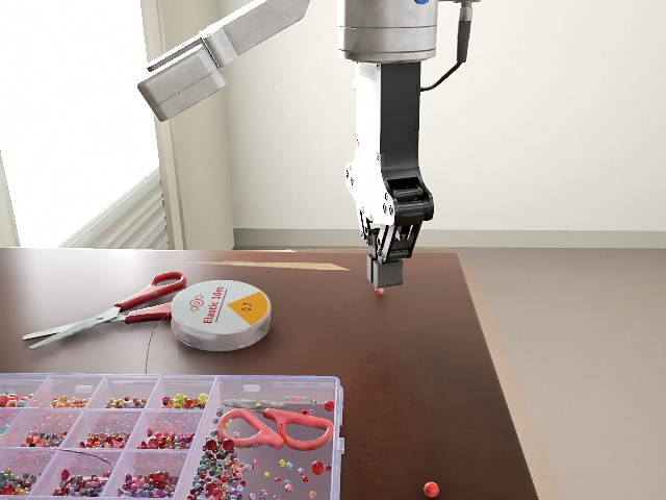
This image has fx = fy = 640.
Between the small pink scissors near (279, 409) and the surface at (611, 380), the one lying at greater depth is the surface at (611, 380).
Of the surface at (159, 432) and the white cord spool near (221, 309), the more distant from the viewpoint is the white cord spool near (221, 309).
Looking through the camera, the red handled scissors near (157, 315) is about 45 cm away.
